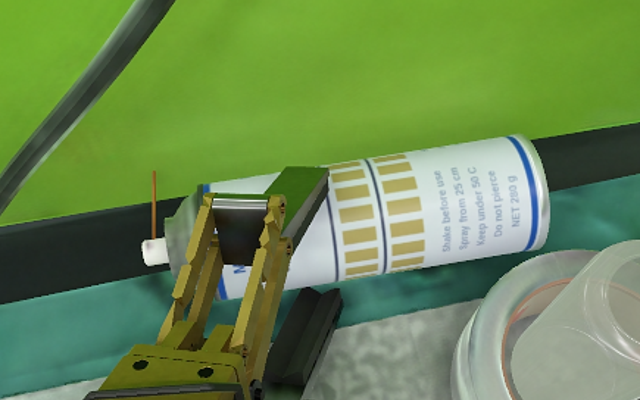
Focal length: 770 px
Of the two, the clear jar @ (574, 352) and the dark cable @ (8, 183), which is closest to the camera? Answer in a sentence.

The dark cable is closest.

Say which is more distant from the camera: the spot at pixel (33, 153) or the clear tape roll @ (478, 369). Answer in a sentence.

That would be the clear tape roll @ (478, 369).

Compute the depth of the spray can @ (465, 222) in camera coordinates. Tell me briefly.

About 376 mm.

depth check: the spot at pixel (162, 394) beyond the spot at pixel (250, 299)?

No.

